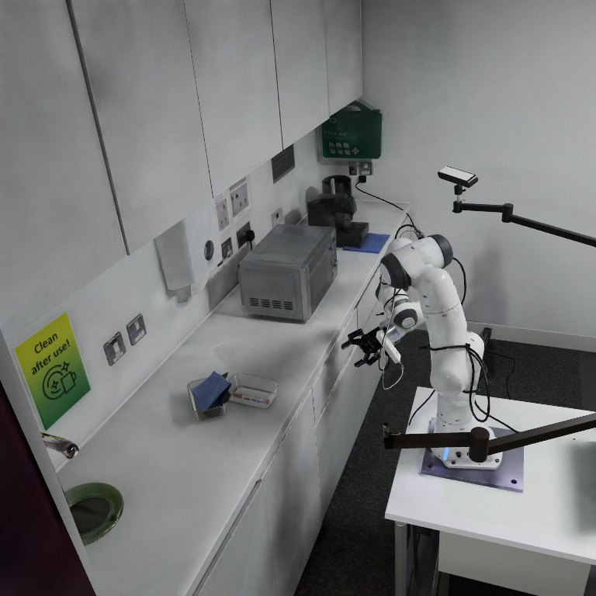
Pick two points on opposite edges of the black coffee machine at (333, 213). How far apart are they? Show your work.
Actual size ~ 34.7 cm
Edges: (315, 196), (363, 241)
Size in the image = sqrt((363 - 315)**2 + (241 - 196)**2) = 66 px
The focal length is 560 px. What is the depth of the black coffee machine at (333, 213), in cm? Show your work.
Distance from the camera = focal length * actual size / size in the image = 560 * 34.7 / 66 = 294.4 cm
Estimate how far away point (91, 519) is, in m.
1.497
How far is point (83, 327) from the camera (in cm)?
171.7
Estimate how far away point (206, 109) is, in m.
1.705
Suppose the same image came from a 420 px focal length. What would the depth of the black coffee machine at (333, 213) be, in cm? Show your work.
Distance from the camera = focal length * actual size / size in the image = 420 * 34.7 / 66 = 220.8 cm
